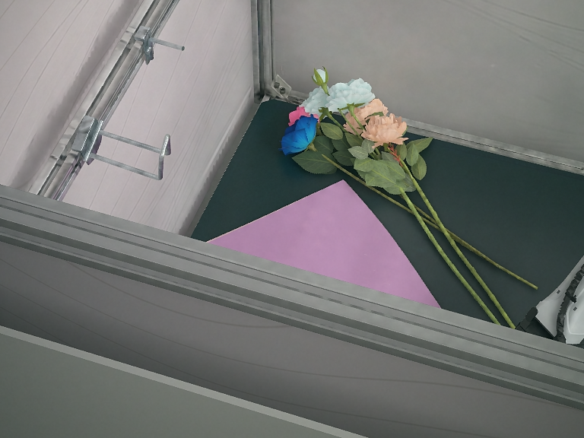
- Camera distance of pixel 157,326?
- 1.3 m
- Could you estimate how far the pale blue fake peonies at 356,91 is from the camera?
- 2.8 m
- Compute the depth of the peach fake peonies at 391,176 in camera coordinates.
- 2.8 m
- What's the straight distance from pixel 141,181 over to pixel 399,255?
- 0.4 m
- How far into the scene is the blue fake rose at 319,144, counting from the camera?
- 2.8 m
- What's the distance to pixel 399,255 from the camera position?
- 2.7 m
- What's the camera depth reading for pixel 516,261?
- 2.7 m
